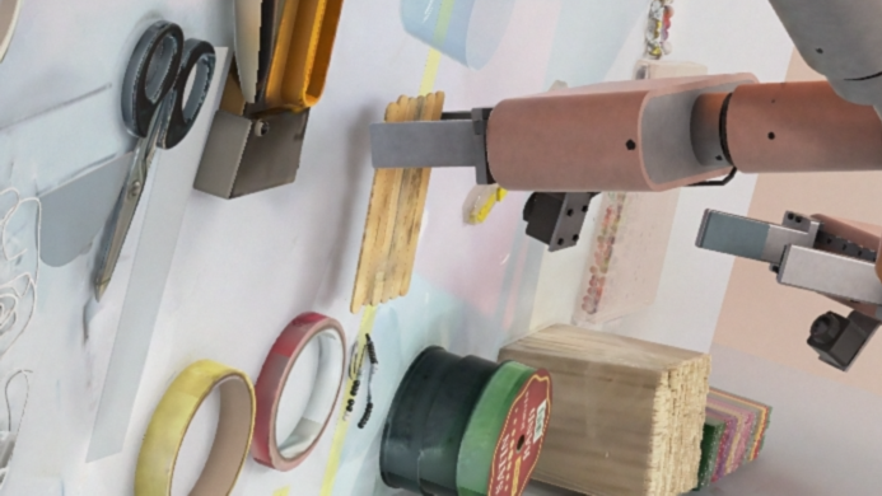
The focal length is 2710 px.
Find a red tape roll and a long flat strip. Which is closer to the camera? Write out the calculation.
Red tape roll: at (262, 425), depth ≈ 137.4 cm
Long flat strip: at (145, 290), depth ≈ 122.5 cm
Comparison: 122.5 < 137.4
Closer: long flat strip
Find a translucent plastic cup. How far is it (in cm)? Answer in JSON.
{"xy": [461, 6], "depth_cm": 138.3}
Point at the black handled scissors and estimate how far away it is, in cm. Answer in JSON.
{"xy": [163, 116], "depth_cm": 118.4}
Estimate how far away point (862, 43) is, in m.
1.111
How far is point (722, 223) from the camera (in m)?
1.557
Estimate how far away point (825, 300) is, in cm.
330.1
